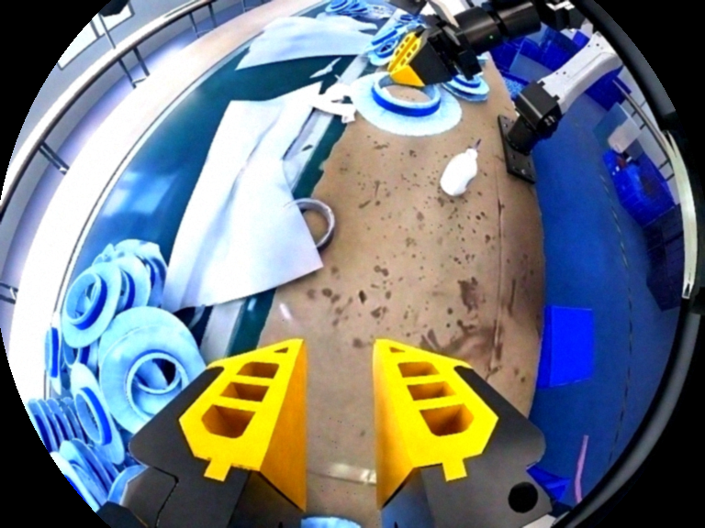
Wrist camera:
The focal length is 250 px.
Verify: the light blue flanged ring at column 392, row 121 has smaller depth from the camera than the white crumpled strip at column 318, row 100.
yes
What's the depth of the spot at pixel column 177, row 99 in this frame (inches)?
17.6
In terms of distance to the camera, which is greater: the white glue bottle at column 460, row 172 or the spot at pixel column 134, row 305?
white glue bottle at column 460, row 172
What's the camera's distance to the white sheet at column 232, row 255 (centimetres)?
29.7
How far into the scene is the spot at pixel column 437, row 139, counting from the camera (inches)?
15.7
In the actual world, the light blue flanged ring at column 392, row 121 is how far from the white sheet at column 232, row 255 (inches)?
9.9
